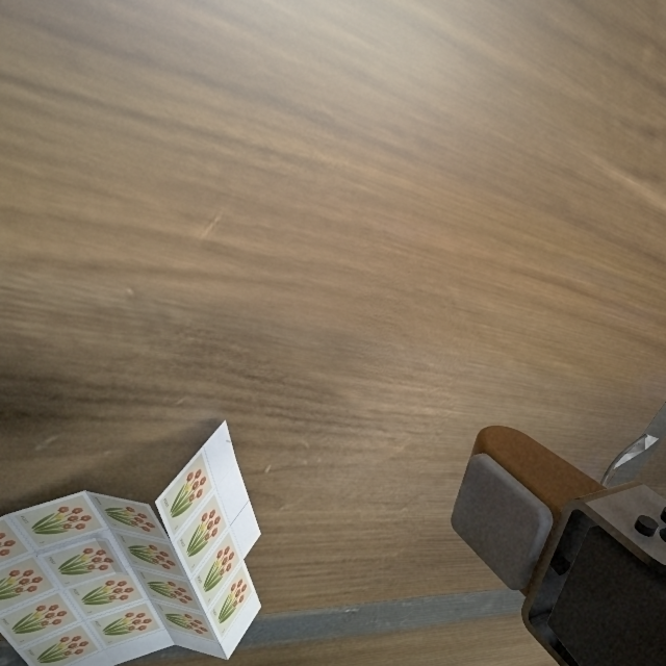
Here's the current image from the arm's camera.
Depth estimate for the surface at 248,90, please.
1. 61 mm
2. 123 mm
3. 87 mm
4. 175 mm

4.

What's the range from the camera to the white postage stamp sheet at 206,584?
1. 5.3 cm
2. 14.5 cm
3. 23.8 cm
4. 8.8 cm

3.

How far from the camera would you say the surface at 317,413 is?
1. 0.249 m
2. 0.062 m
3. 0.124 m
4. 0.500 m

1.

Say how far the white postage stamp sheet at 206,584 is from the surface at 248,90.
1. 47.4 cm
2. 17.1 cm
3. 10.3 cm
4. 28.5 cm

2.

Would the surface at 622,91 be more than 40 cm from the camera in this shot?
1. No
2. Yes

1.

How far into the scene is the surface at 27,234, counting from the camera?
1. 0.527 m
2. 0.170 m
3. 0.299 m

2.

